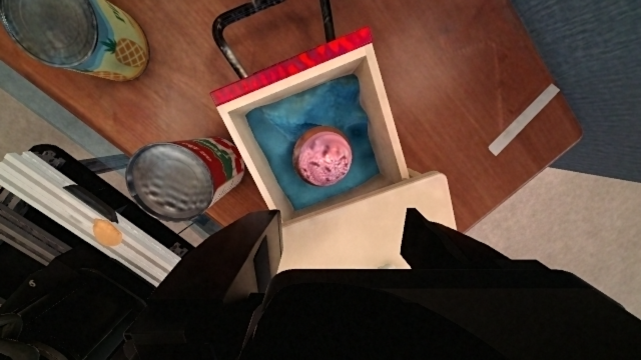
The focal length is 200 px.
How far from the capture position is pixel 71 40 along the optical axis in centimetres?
15.1

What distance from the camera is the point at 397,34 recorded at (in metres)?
0.206

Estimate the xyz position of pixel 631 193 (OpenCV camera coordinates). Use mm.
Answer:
(1584, 69, 1028)

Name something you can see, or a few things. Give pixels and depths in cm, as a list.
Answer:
- pink cupcake (315,164): 14.6 cm
- drawer (255,87): 13.4 cm

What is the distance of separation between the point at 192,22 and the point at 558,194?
5.115ft

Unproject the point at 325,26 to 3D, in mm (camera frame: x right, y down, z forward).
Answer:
(4, -126, 165)

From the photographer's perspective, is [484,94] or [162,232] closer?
[484,94]

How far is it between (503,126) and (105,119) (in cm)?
44.0

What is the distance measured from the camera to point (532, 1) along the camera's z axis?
0.193 m

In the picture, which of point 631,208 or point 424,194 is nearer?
point 424,194

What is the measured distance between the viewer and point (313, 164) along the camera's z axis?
0.147 metres

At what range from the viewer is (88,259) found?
234mm

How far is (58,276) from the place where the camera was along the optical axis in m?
0.219

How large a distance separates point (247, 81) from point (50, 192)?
10.98 inches

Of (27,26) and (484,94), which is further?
(484,94)

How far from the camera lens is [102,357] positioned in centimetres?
20.5

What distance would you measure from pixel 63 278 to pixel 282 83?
0.319 meters

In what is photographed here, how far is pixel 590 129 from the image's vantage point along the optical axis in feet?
0.788
